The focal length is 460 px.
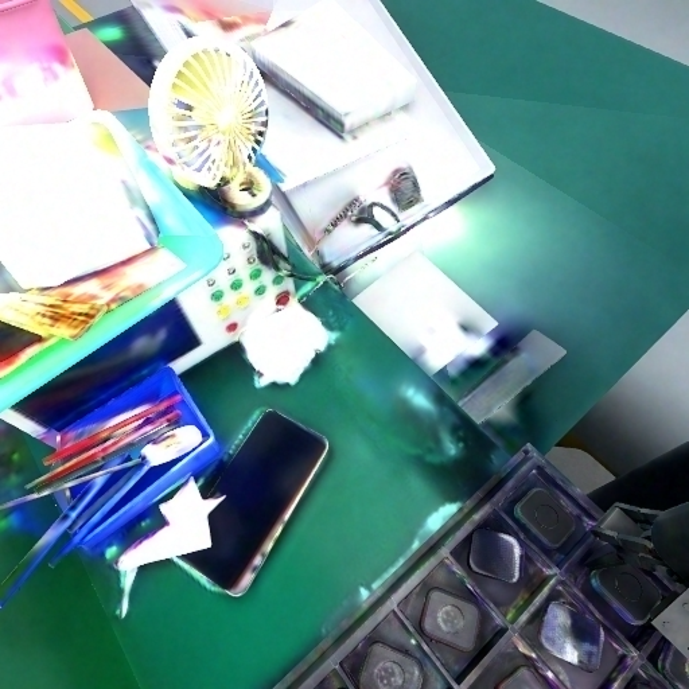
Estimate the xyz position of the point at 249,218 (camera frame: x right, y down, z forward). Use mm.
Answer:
(-90, -120, 435)

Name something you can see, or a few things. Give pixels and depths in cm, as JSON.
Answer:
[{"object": "black smartphone", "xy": [259, 489], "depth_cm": 44.4}, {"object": "small fan", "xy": [214, 128], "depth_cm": 38.4}, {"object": "turquoise basket", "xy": [194, 237], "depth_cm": 38.0}, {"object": "white rectangular box", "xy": [330, 69], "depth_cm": 82.6}]

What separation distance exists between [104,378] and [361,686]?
35.0 centimetres

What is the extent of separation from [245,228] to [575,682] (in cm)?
47.7

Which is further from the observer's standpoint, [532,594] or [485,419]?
[485,419]

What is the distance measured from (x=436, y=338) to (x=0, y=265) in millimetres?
463

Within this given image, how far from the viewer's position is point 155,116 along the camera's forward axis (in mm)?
359

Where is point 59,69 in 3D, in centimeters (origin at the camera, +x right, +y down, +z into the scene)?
(-29.8, -28.8, 47.9)

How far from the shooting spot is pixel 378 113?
2.637 ft

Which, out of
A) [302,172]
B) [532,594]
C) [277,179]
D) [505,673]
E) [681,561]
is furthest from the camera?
[302,172]

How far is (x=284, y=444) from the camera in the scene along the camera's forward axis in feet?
1.529

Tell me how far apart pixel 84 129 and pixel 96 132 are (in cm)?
1.1

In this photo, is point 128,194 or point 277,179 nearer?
point 128,194

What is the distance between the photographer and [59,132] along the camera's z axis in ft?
1.412

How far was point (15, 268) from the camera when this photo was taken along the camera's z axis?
37.1 cm

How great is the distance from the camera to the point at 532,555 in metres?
0.414

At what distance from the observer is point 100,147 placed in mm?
438

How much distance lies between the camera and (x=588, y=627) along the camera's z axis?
0.377m
